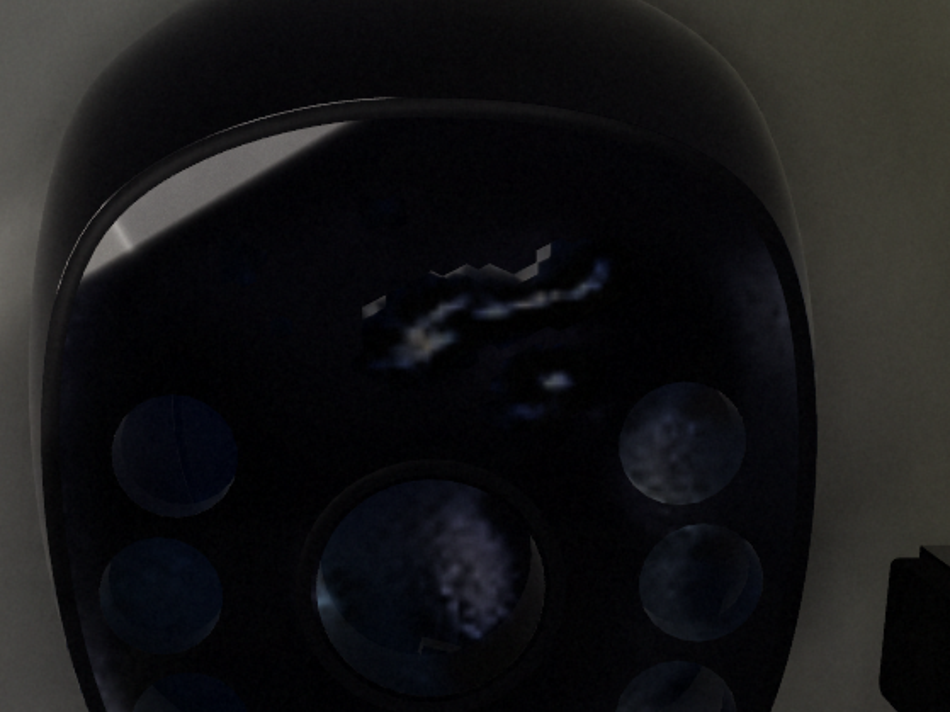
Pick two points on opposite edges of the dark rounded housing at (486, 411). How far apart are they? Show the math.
Physical span ≈ 6.9 cm
Endpoints: (29, 411), (817, 411)
Span in pixels = 817 − 29 = 788 px
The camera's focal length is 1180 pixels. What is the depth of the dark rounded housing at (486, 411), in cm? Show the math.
Depth = focal length × physical span ÷ span in pixels = 1180 × 6.9 ÷ 788 = 10.3 cm
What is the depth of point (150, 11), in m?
0.135
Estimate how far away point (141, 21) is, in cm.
13.5
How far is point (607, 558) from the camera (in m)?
0.105
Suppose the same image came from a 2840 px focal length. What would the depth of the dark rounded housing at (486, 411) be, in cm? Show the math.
Depth = focal length × physical span ÷ span in pixels = 2840 × 6.9 ÷ 788 = 24.9 cm
